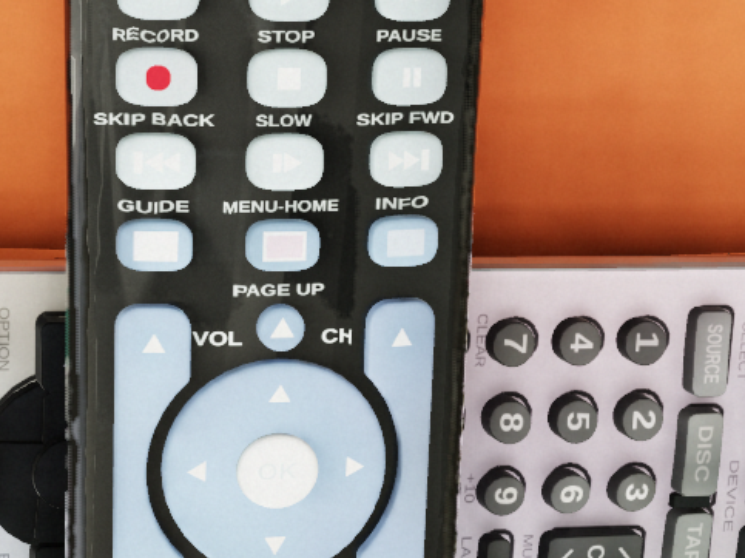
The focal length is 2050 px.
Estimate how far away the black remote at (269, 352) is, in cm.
23.6
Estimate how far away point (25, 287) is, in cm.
25.4
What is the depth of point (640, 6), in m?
0.27
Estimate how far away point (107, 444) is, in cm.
23.2
